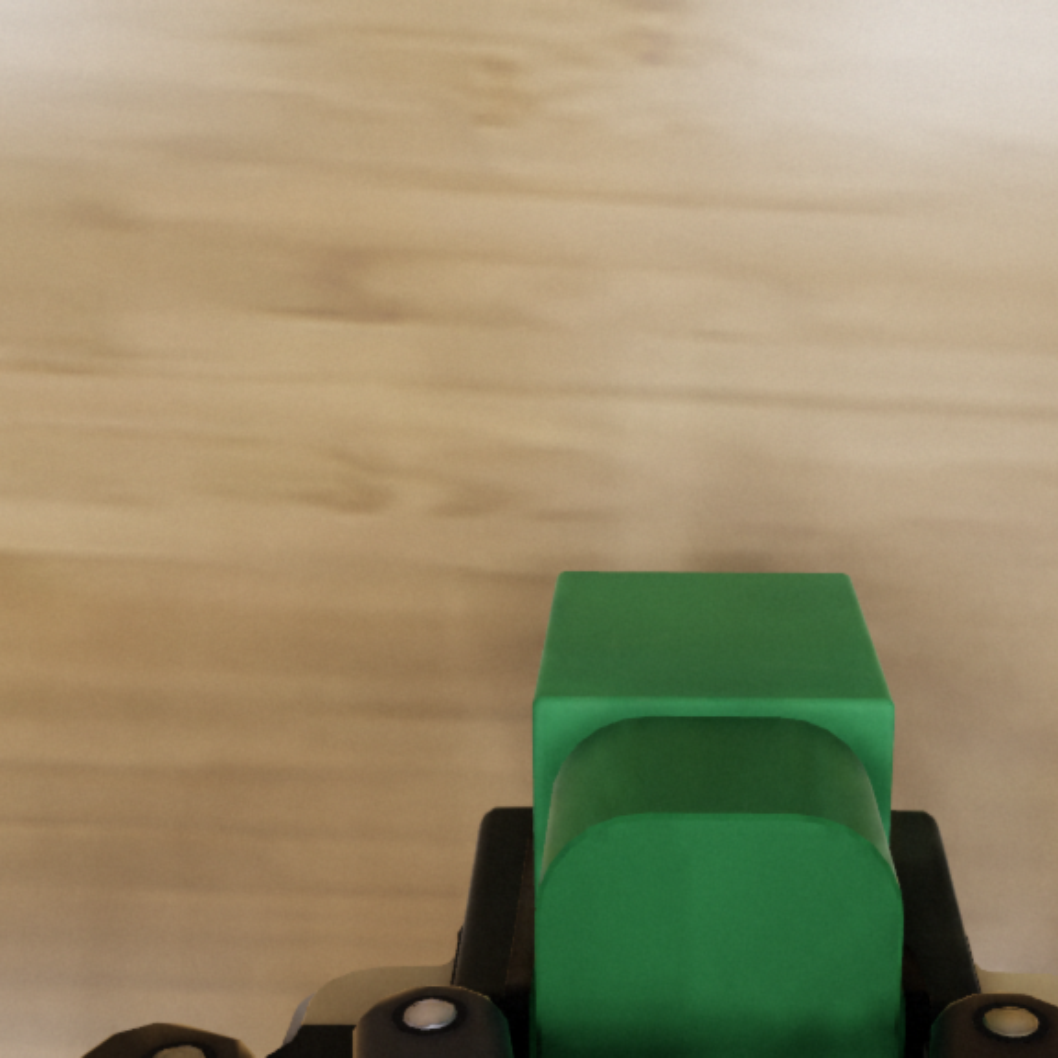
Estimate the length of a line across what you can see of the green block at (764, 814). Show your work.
True span ≈ 3.1 cm
Edges: (533, 814), (890, 814)
Apparent span = 890 − 533 = 357 px
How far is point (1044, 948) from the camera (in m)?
0.239
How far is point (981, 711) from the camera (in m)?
0.230
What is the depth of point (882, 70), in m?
0.210
